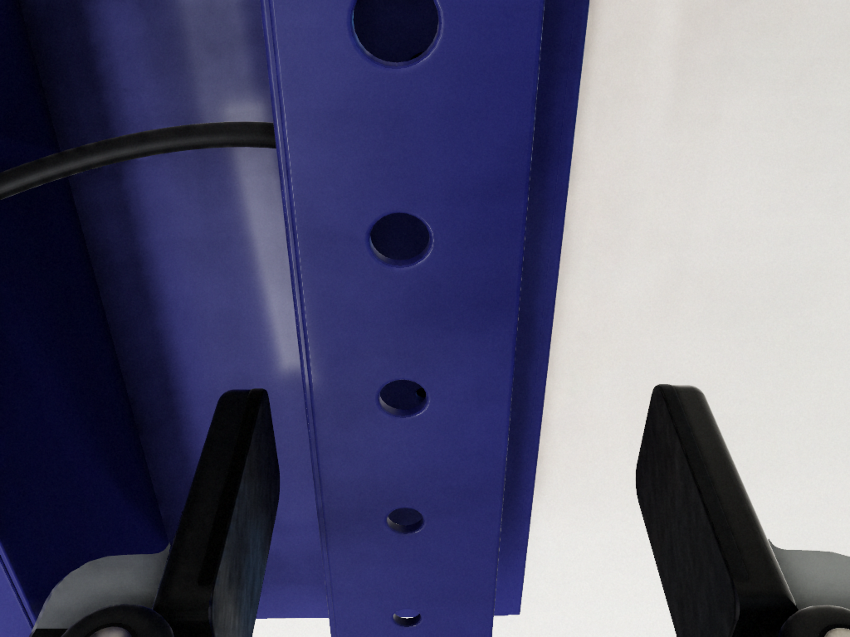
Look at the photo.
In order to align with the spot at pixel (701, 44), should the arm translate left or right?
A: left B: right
B

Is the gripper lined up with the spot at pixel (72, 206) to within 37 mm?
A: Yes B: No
B

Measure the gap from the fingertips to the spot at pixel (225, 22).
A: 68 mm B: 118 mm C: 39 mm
A

